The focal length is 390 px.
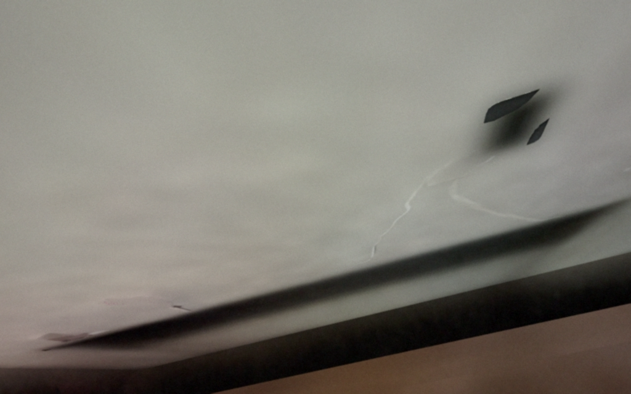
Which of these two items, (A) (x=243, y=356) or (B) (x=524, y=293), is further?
(A) (x=243, y=356)

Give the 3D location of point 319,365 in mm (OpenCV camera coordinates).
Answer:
(16, 677, 1552)

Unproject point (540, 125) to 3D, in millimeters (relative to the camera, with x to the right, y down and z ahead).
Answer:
(283, -91, 489)

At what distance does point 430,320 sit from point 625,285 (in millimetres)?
713

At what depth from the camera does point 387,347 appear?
4.996 ft

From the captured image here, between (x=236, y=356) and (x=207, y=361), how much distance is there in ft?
0.437

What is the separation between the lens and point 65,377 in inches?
52.49

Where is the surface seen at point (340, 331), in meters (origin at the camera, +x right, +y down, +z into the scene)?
(0.102, 0.552, 1.590)

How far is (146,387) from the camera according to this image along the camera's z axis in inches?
66.14

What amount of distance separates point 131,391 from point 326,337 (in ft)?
2.789

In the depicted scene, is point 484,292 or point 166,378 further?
point 166,378

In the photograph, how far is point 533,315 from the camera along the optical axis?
1.451 meters

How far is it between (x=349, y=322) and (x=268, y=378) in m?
0.400

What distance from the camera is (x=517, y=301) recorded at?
4.869ft

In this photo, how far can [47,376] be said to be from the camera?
1.271 meters

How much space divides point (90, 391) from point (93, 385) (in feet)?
0.081

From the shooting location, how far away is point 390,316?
1.569 meters

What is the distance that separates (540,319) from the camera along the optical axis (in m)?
1.441

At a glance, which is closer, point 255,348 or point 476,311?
point 476,311

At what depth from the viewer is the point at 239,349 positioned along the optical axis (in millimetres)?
1656

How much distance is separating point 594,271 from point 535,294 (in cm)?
23.2
